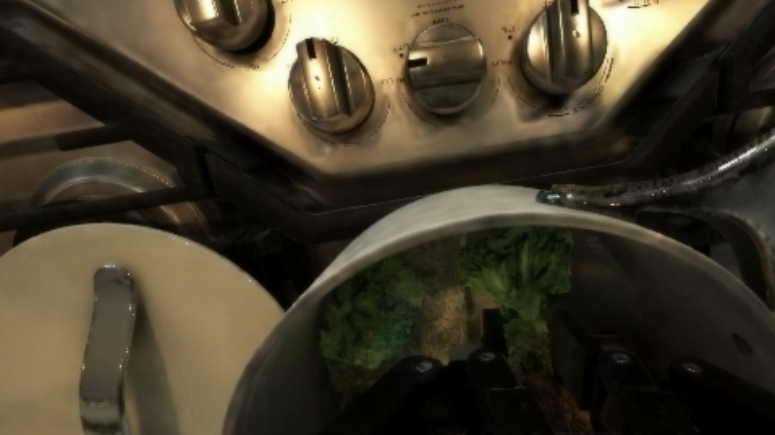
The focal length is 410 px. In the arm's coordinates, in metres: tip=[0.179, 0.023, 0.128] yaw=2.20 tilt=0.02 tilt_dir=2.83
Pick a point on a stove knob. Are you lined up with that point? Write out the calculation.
Stove knob: pixel (573, 28)
Where the gripper would land: (508, 292)
Gap right in the image ≈ 0.027 m
Gap up in the image ≈ 0.125 m
Image right, in the arm's axes = (cos(yaw), sin(yaw)) = (cos(2.20), sin(2.20)) = (-0.589, 0.808)
Image up, in the arm's axes = (-sin(yaw), cos(yaw)) = (-0.808, -0.589)
Move = gap right × image right + gap up × image up = 0.027 × (-0.589, 0.808) + 0.125 × (-0.808, -0.589) = (-0.117, -0.052) m
New position = tip + move = (0.179, 0.023) + (-0.117, -0.052) = (0.062, -0.029) m
Length of the move = √((-0.117)² + (-0.052)²) = 0.128 m
Lined up (within 0.02 m)? 0.128 ≥ 0.02, so no
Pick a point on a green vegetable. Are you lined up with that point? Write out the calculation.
Green vegetable: pixel (379, 293)
Where the gripper would land: (508, 292)
Gap right in the image ≈ -0.062 m
Gap up in the image ≈ 0.008 m
Image right, in the arm's axes = (cos(yaw), sin(yaw)) = (cos(2.20), sin(2.20)) = (-0.589, 0.808)
Image up, in the arm's axes = (-sin(yaw), cos(yaw)) = (-0.808, -0.589)
Move = gap right × image right + gap up × image up = -0.062 × (-0.589, 0.808) + 0.008 × (-0.808, -0.589) = (0.030, -0.055) m
New position = tip + move = (0.179, 0.023) + (0.030, -0.055) = (0.209, -0.032) m
Length of the move = √(0.030² + (-0.055)²) = 0.063 m
Lined up (within 0.02 m)? 0.063 ≥ 0.02, so no
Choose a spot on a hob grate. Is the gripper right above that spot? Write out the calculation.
Hob grate: pixel (118, 117)
Where the gripper would land: (508, 292)
Gap right in the image ≈ -0.197 m
Gap up in the image ≈ 0.085 m
Image right, in the arm's axes = (cos(yaw), sin(yaw)) = (cos(2.20), sin(2.20)) = (-0.589, 0.808)
Image up, in the arm's axes = (-sin(yaw), cos(yaw)) = (-0.808, -0.589)
Move = gap right × image right + gap up × image up = -0.197 × (-0.589, 0.808) + 0.085 × (-0.808, -0.589) = (0.047, -0.209) m
New position = tip + move = (0.179, 0.023) + (0.047, -0.209) = (0.226, -0.186) m
Length of the move = √(0.047² + (-0.209)²) = 0.214 m
Lined up (within 0.02 m)? 0.214 ≥ 0.02, so no
